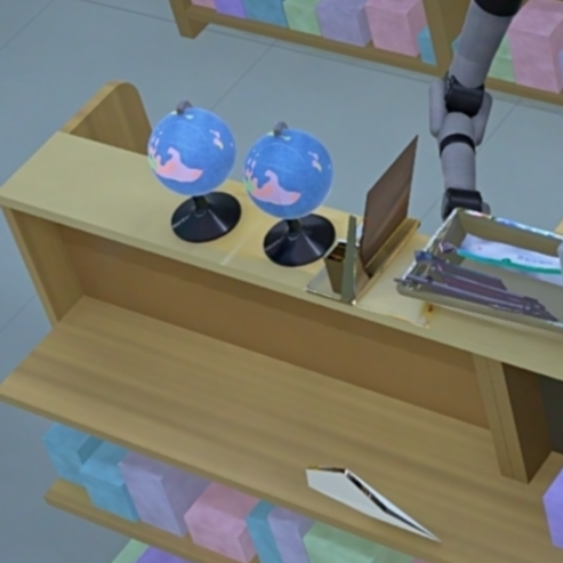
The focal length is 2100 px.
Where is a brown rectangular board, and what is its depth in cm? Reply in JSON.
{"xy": [391, 207], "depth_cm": 343.4}
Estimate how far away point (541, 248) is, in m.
3.355
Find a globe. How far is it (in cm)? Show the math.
Pixel: (176, 143)
Endpoints: (161, 182), (236, 157)
Span in the image = √((236 − 161)² + (182 − 157)²) = 79 px
True span ≈ 13.2 cm
Depth = focal length × true span ÷ span in the image = 2100 × 13.2 ÷ 79 = 350.9 cm
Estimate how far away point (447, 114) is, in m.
3.757
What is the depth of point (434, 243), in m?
3.373
